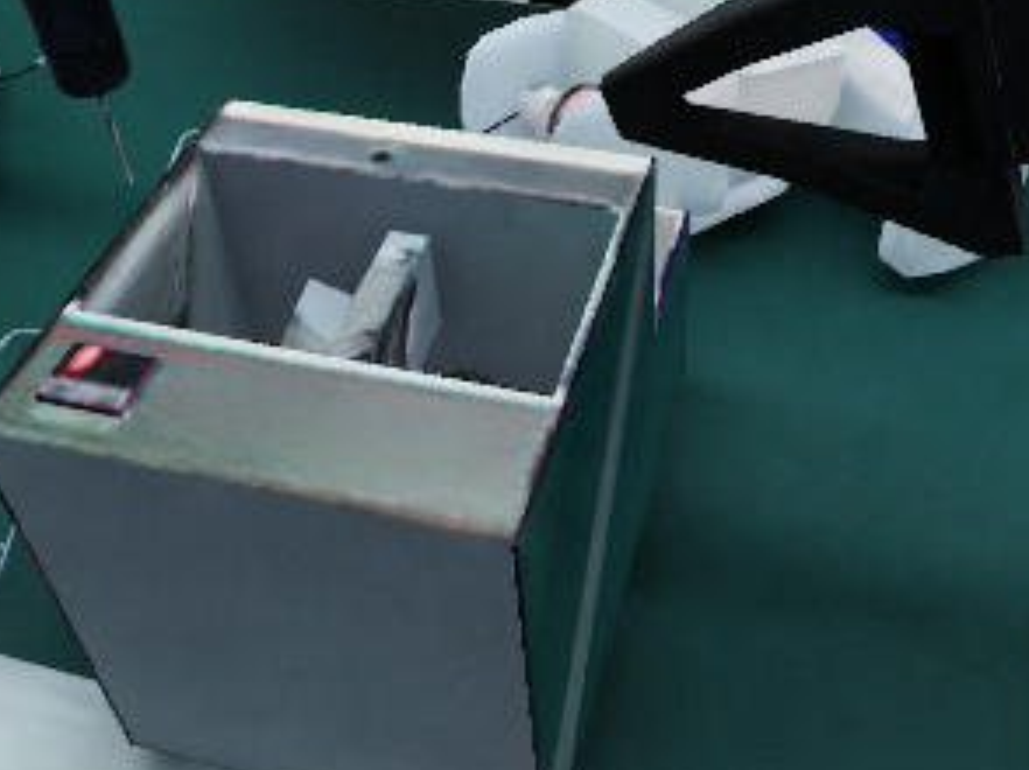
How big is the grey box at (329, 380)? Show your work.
Actual size ≈ 18.7 cm
Edge pixels: (226, 769), (398, 123)
Apparent size = sqrt((398 - 226)^2 + (769 - 123)^2) = 669 px
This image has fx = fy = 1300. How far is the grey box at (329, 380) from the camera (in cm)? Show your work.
Depth = focal length * actual size / apparent size = 1300 * 18.7 / 669 = 36.3 cm
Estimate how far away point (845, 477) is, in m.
0.449
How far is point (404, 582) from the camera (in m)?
0.280
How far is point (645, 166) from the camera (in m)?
0.346
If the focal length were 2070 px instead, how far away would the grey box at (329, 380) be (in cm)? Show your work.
Depth = focal length * actual size / apparent size = 2070 * 18.7 / 669 = 57.9 cm
